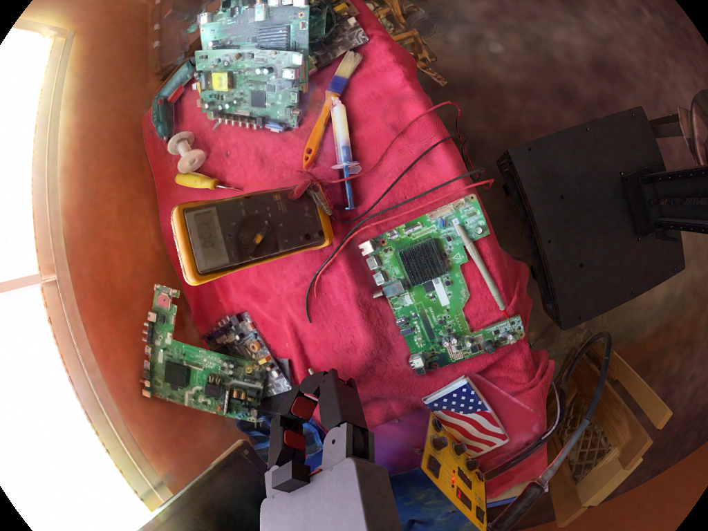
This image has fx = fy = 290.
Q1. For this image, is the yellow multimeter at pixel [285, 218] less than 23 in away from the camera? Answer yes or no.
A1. yes

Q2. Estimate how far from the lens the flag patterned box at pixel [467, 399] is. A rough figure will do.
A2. about 13 in

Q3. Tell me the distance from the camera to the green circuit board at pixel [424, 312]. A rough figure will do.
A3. about 14 in

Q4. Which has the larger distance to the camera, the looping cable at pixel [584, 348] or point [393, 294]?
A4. the looping cable at pixel [584, 348]

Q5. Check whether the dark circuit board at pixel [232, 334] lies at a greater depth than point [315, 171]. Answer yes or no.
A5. yes

